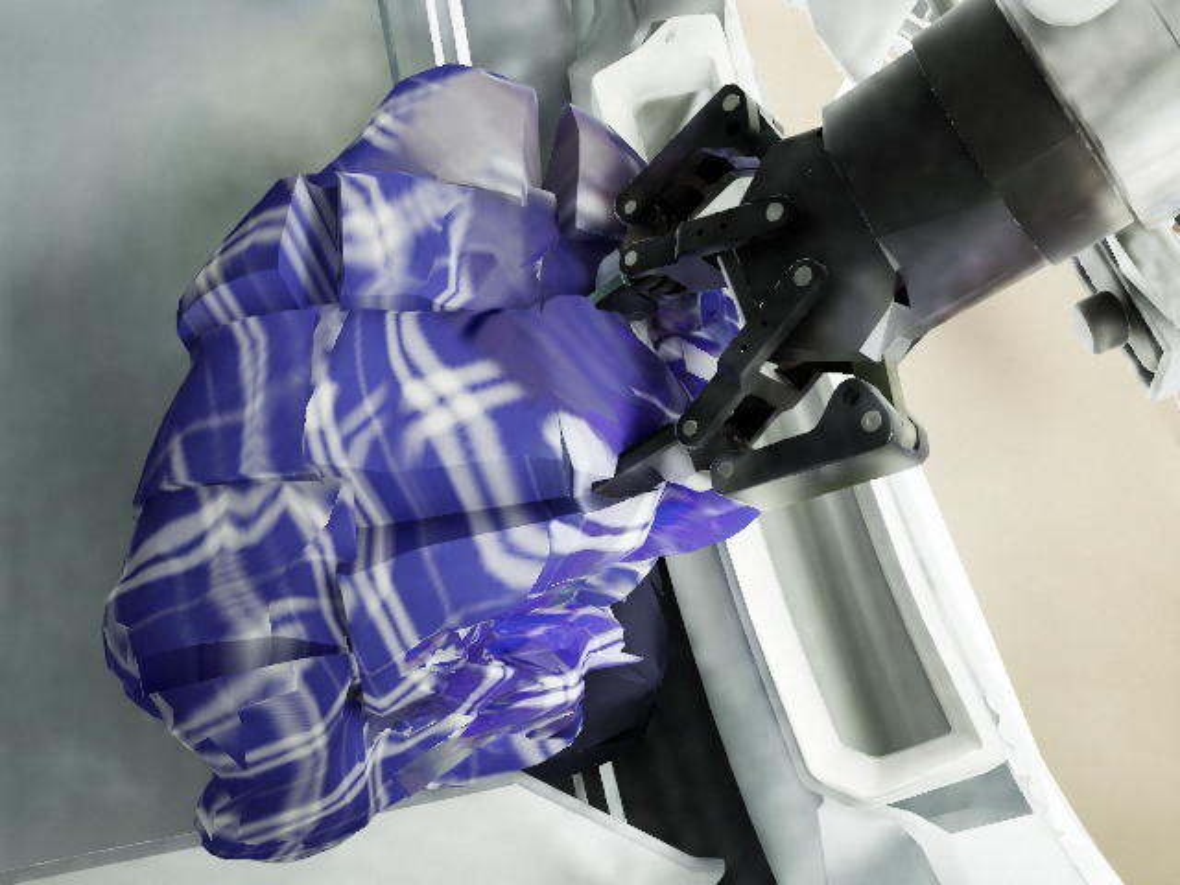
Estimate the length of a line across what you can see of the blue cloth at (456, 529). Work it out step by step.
True size ≈ 20.3 cm
Edge pixels: (181, 296), (617, 665)
Size in pixels = √((617 − 181)² + (665 − 296)²) = 571 px
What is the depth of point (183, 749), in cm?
54.3
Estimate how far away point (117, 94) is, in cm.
58.0
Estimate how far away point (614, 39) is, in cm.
57.2
